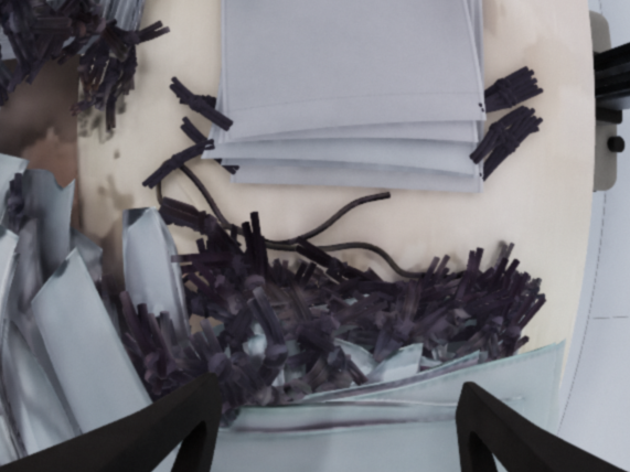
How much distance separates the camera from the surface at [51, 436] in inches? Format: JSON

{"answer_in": 6.0}

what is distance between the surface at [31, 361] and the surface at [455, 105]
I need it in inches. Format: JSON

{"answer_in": 10.6}

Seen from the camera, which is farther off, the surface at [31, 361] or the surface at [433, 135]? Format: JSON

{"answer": "surface at [433, 135]"}

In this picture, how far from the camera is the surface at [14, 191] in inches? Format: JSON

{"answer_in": 6.1}

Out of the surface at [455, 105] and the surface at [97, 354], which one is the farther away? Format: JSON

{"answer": "surface at [455, 105]"}

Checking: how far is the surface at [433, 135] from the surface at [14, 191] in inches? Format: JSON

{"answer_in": 9.1}

